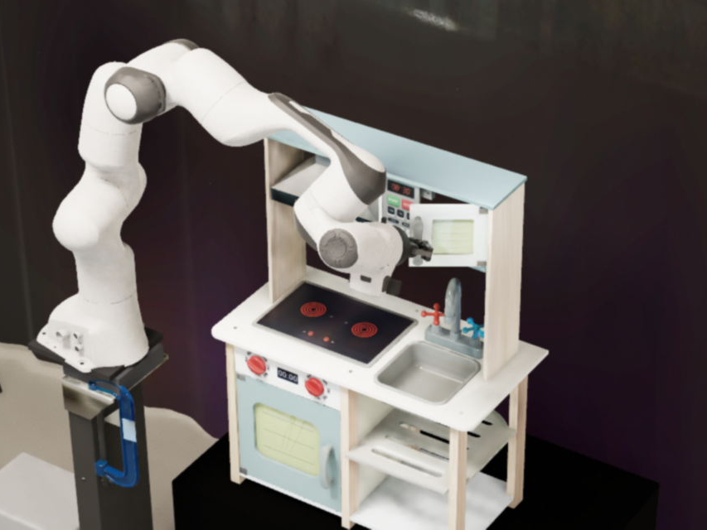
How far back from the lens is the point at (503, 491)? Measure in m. 4.59m
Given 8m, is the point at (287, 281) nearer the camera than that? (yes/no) yes
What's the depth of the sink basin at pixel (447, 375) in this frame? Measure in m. 4.42m
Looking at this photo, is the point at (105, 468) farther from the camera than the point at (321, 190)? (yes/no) yes
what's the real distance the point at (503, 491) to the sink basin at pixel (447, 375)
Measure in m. 0.32m
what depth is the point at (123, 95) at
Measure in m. 3.92m
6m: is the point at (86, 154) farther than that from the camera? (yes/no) no
